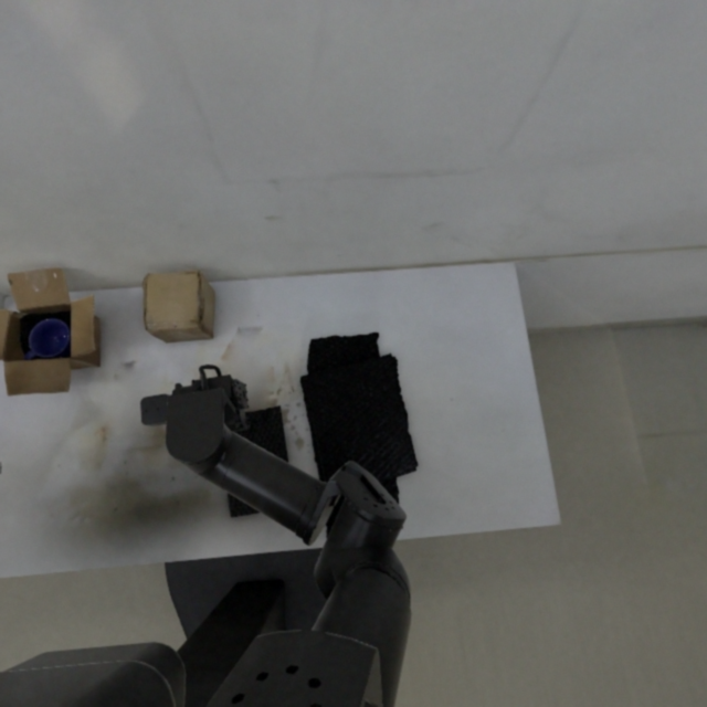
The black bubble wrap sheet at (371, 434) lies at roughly 0.94 m from the camera.
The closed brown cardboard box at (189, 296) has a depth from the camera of 0.91 m.
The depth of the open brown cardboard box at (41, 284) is 0.88 m.
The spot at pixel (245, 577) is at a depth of 1.29 m.
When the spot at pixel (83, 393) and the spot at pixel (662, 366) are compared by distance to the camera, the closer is the spot at pixel (83, 393).
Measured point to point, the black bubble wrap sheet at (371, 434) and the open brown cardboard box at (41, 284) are 0.74 m apart.
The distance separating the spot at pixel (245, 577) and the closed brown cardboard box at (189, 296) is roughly 0.87 m.
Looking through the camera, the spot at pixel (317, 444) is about 0.93 m away.
